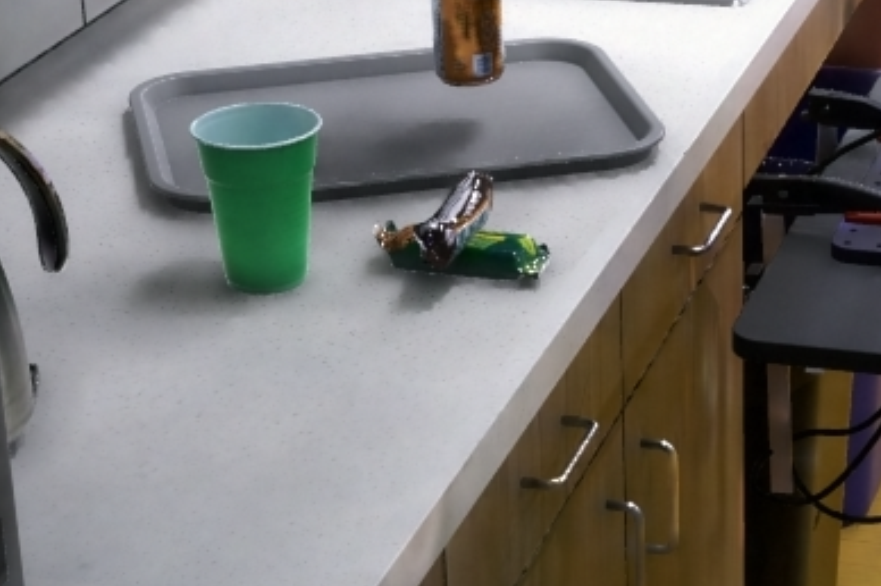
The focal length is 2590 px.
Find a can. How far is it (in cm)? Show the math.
Position in the image: (480, 14)
Opposite edges: (431, 18), (501, 14)
Apparent size = √((501 − 431)² + (18 − 14)²) = 70 px
Actual size ≈ 5.7 cm
Depth = focal length × actual size / apparent size = 2590 × 5.7 / 70 = 210.9 cm
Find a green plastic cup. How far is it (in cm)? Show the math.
Position in the image: (237, 155)
Opposite edges: (255, 102), (255, 295)
Apparent size = 295 − 102 = 193 px
Actual size ≈ 14.1 cm
Depth = focal length × actual size / apparent size = 2590 × 14.1 / 193 = 189.2 cm
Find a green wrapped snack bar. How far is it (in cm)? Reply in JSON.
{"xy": [498, 264], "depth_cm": 185.9}
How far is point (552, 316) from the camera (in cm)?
180.8
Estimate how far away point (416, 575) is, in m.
1.534
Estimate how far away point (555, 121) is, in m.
2.170
